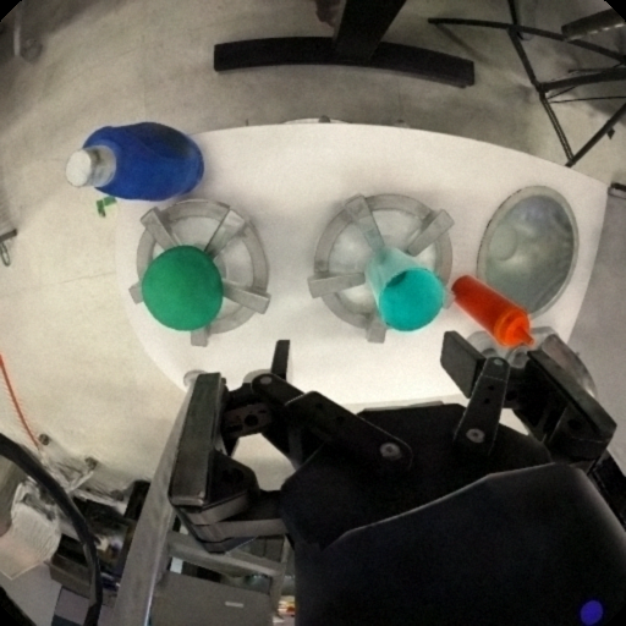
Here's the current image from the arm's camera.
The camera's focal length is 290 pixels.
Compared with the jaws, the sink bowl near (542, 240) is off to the right.
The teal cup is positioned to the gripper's right.
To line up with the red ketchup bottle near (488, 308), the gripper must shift right.
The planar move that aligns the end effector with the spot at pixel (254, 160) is seventy-six millimetres to the left and one hundred seventeen millimetres up.
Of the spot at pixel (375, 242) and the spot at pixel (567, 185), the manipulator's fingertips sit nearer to the spot at pixel (375, 242).
